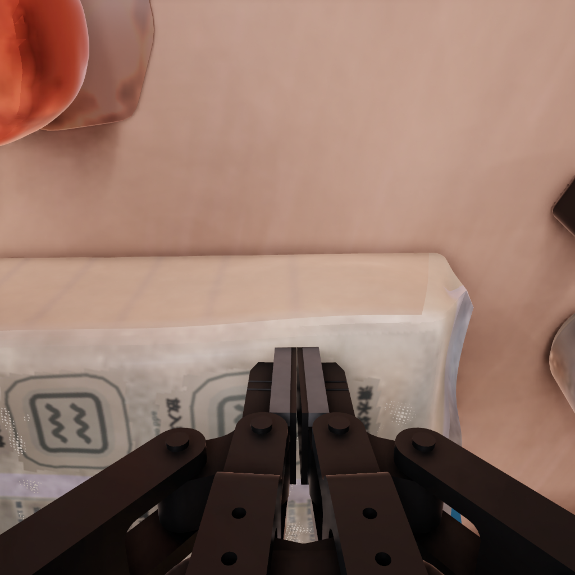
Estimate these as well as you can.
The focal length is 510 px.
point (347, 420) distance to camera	4.6 in
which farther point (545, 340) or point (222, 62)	point (545, 340)
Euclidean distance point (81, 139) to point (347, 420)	5.7 in
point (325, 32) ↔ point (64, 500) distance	6.1 in
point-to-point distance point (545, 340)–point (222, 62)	7.6 in
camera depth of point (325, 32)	6.7 in
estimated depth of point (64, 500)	3.8 in
